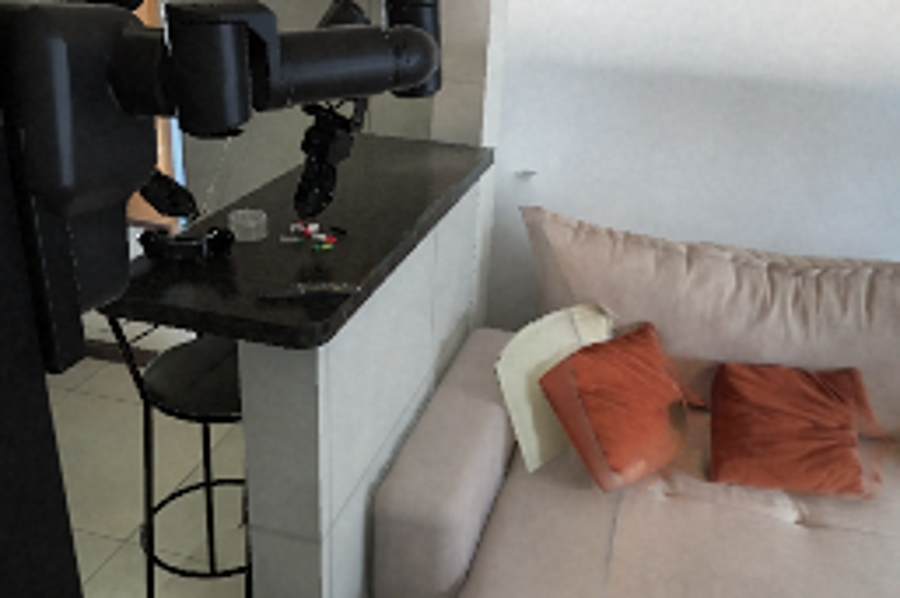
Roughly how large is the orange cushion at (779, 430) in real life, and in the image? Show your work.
Real size: about 36.0 cm
Endpoints: (710, 430), (857, 430)
Apparent size = 857 - 710 = 147 px
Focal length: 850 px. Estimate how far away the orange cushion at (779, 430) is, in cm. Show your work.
Depth = focal length * real size / apparent size = 850 * 36.0 / 147 = 208.2 cm
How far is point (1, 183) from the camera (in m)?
0.884
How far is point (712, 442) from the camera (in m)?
2.209
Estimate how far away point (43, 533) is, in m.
1.042
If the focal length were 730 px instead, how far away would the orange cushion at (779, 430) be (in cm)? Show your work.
Depth = focal length * real size / apparent size = 730 * 36.0 / 147 = 178.8 cm
